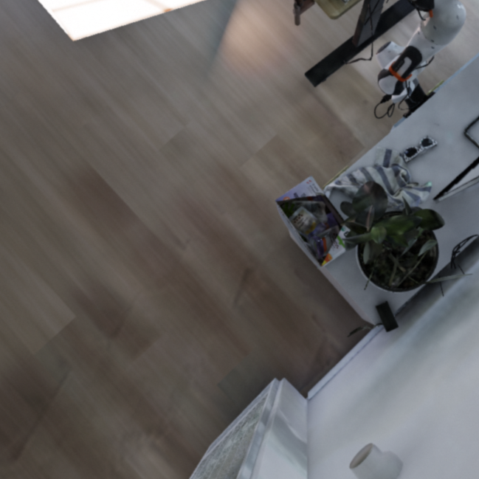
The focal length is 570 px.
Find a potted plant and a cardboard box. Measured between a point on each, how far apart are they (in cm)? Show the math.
Potted plant: at (406, 235), depth ≈ 149.1 cm
Cardboard box: at (310, 188), depth ≈ 174.9 cm
Offset in the image plane ≈ 28.9 cm
Depth offset = 174.9 - 149.1 = 25.8 cm
Straight-line distance = √(offset in the image plane² + depth offset²) = √(28.9² + 25.8²) = 38.7 cm
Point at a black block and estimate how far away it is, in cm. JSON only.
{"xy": [387, 314], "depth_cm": 180.7}
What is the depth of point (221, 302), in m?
2.415
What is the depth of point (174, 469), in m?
2.320
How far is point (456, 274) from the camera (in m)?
1.998
